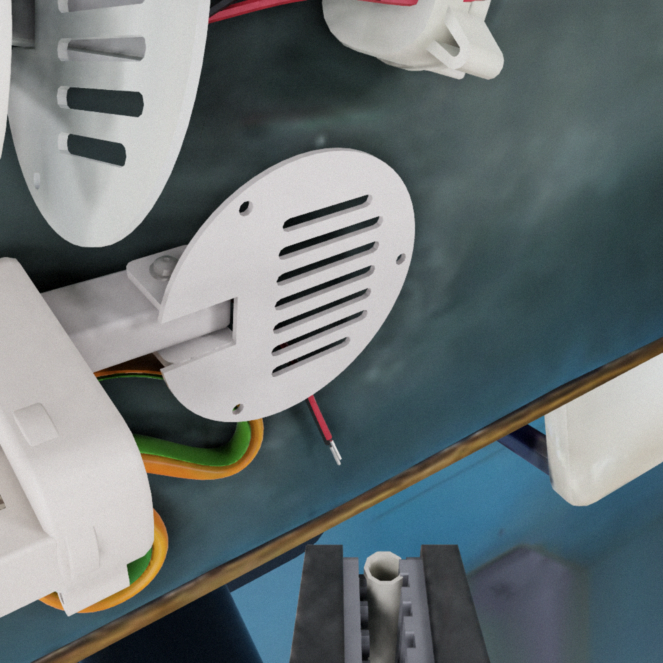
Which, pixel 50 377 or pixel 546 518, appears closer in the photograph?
pixel 50 377

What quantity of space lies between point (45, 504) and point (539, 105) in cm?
18.7

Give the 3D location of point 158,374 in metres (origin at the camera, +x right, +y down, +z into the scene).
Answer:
(-0.047, 0.012, 0.209)

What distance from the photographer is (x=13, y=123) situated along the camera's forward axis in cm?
16.0

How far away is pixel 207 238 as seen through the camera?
0.173 meters

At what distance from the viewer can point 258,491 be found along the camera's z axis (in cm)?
25.9

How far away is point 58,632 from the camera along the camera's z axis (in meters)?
0.248

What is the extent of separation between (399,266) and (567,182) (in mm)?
75

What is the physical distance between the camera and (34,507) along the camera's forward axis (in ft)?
0.441

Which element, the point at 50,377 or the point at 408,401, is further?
the point at 408,401

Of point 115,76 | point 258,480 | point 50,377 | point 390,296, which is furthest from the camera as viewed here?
point 258,480

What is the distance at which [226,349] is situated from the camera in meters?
0.199

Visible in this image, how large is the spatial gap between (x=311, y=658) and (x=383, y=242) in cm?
14.5

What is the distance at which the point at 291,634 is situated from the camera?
5.198ft

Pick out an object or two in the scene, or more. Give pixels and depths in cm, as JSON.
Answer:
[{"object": "orange handled scissors", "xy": [153, 459], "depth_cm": 22.1}, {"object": "white fixture", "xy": [47, 425], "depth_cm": 13.8}]

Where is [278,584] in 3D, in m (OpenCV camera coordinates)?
(-0.105, 0.496, 1.501)

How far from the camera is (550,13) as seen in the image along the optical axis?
227mm

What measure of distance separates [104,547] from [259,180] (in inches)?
3.34
